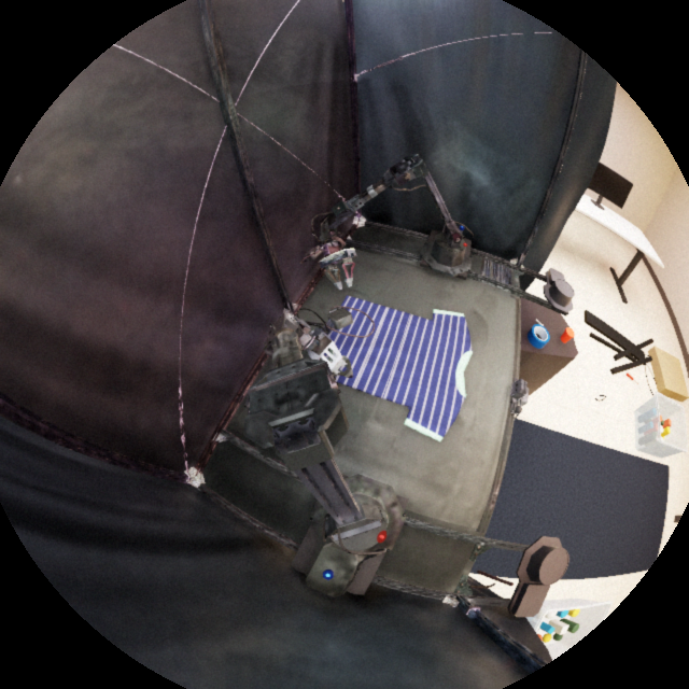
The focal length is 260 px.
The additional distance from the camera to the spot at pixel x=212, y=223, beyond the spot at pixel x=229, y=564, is 15 centimetres.
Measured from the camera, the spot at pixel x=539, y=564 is 33 centimetres away.
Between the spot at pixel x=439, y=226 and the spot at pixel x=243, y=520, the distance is 127 centimetres.
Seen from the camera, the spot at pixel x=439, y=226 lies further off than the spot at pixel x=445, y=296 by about 15 centimetres.
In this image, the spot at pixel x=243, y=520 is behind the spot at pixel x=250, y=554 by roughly 15 centimetres.
